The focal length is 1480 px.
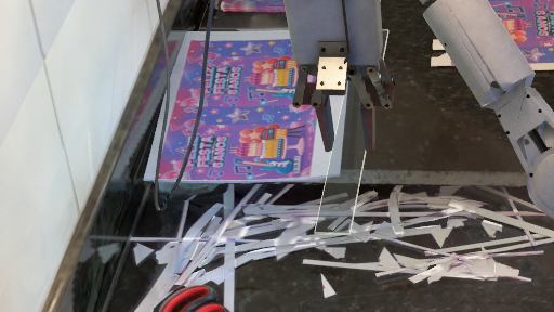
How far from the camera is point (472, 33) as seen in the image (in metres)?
1.242

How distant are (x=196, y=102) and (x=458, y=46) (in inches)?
21.36

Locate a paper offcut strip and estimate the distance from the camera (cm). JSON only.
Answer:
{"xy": [240, 221], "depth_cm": 161.8}

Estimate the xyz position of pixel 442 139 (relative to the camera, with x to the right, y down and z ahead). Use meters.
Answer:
(0.182, -0.019, 1.639)

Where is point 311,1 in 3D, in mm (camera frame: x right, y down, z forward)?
(31, -141, 1361)

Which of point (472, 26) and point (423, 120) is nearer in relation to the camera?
point (472, 26)

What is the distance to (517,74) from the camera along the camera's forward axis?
1.236 metres

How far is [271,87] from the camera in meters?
1.745

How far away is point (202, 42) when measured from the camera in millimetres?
1834

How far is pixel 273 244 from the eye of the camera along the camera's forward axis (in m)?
1.579

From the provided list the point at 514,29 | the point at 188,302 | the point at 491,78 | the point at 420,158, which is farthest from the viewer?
the point at 514,29

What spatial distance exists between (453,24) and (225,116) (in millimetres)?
507

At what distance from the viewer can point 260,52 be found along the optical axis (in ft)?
5.931

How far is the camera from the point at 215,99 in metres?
1.735

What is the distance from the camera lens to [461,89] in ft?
5.616

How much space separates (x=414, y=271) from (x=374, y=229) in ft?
0.249

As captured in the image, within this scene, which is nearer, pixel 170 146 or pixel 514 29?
pixel 170 146

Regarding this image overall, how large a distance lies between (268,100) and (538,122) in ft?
1.761
